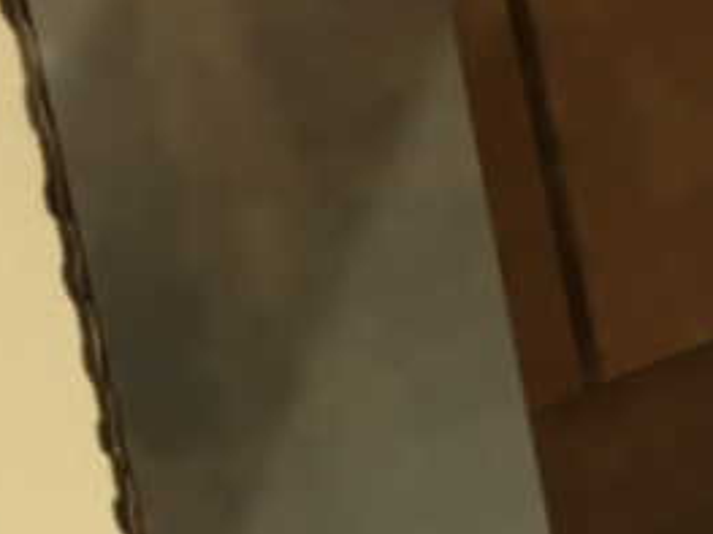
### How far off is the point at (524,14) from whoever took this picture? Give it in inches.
16.2 inches

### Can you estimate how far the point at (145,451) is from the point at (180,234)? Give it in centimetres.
1.6 centimetres

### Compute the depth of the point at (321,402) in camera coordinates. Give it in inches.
7.2 inches

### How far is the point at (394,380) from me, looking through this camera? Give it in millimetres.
189 millimetres

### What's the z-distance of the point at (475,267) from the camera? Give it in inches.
7.7 inches

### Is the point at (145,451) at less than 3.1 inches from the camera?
no

